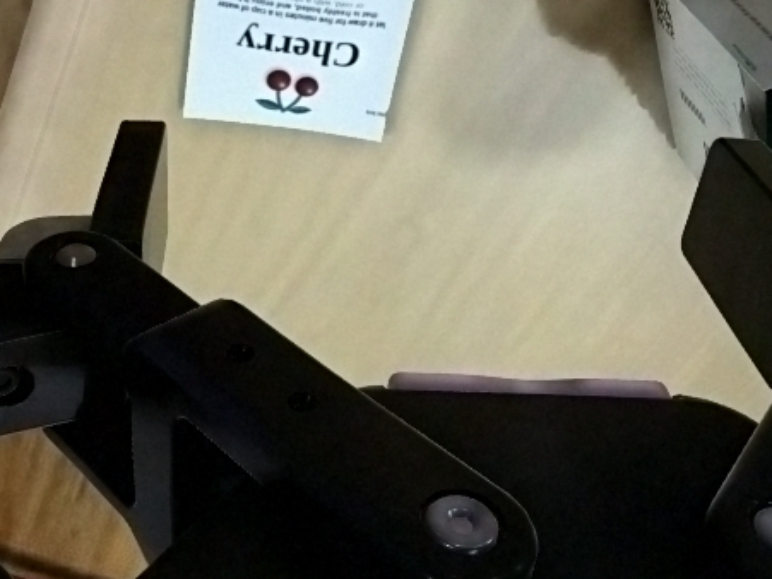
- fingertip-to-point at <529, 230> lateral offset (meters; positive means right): 0.068
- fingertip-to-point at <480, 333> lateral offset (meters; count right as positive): 0.056
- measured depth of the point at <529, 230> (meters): 0.350
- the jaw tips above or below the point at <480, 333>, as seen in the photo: above
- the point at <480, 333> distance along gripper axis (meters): 0.147
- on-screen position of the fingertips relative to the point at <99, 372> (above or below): above
